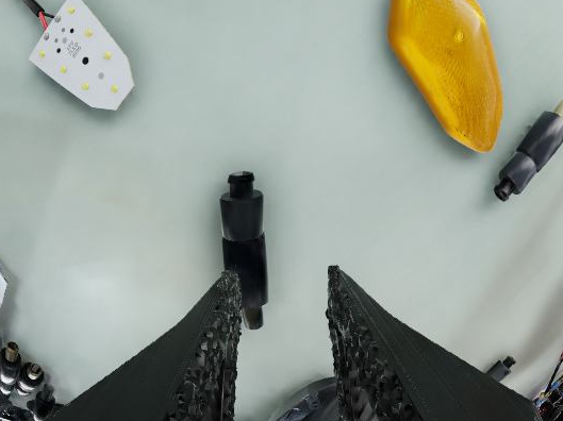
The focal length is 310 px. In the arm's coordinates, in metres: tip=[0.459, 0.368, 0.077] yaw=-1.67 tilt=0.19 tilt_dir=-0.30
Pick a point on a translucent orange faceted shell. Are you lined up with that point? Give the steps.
Translucent orange faceted shell: at (447, 47)
Where the gripper would land: (278, 246)
Error right in the picture ≈ 0.063 m
Error up in the picture ≈ 0.082 m
Picture right, in the arm's axes = (cos(yaw), sin(yaw)) = (cos(-1.67), sin(-1.67)) = (-0.099, -0.995)
Picture up, in the arm's axes = (-sin(yaw), cos(yaw)) = (0.995, -0.099)
Move = error right × picture right + error up × picture up = 0.063 × (-0.099, -0.995) + 0.082 × (0.995, -0.099) = (0.075, -0.071) m
New position = tip + move = (0.459, 0.368) + (0.075, -0.071) = (0.534, 0.297) m
Distance to move = √(0.075² + (-0.071)²) = 0.103 m
Lined up (within 0.02 m)? 0.103 ≥ 0.02, so no
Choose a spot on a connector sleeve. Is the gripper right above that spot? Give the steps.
Connector sleeve: at (235, 236)
Where the gripper would land: (278, 246)
Error right in the picture ≈ -0.016 m
Error up in the picture ≈ 0.013 m
Picture right, in the arm's axes = (cos(yaw), sin(yaw)) = (cos(-1.67), sin(-1.67)) = (-0.099, -0.995)
Picture up, in the arm's axes = (-sin(yaw), cos(yaw)) = (0.995, -0.099)
Move = error right × picture right + error up × picture up = -0.016 × (-0.099, -0.995) + 0.013 × (0.995, -0.099) = (0.015, 0.015) m
New position = tip + move = (0.459, 0.368) + (0.015, 0.015) = (0.474, 0.383) m
Distance to move = √(0.015² + 0.015²) = 0.021 m
Lined up (within 0.02 m)? 0.021 ≥ 0.02, so no
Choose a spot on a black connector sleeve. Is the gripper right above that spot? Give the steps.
Black connector sleeve: at (536, 141)
Where the gripper would land: (278, 246)
Error right in the picture ≈ 0.120 m
Error up in the picture ≈ 0.047 m
Picture right, in the arm's axes = (cos(yaw), sin(yaw)) = (cos(-1.67), sin(-1.67)) = (-0.099, -0.995)
Picture up, in the arm's axes = (-sin(yaw), cos(yaw)) = (0.995, -0.099)
Move = error right × picture right + error up × picture up = 0.120 × (-0.099, -0.995) + 0.047 × (0.995, -0.099) = (0.035, -0.124) m
New position = tip + move = (0.459, 0.368) + (0.035, -0.124) = (0.494, 0.244) m
Distance to move = √(0.035² + (-0.124)²) = 0.129 m
Lined up (within 0.02 m)? 0.129 ≥ 0.02, so no
